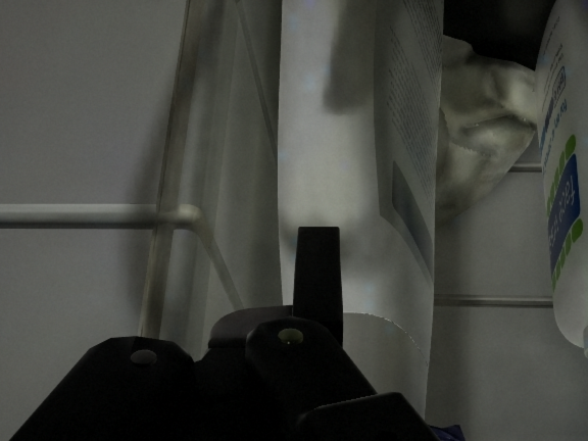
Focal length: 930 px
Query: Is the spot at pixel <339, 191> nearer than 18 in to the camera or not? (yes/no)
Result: yes
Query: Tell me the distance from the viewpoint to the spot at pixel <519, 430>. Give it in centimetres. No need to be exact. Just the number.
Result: 41
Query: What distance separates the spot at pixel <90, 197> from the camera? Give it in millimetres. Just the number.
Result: 216
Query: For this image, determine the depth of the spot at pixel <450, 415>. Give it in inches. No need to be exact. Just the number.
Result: 17
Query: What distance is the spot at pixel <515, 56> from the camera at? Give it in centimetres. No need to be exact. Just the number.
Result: 44
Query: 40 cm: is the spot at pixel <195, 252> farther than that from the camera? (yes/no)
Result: no
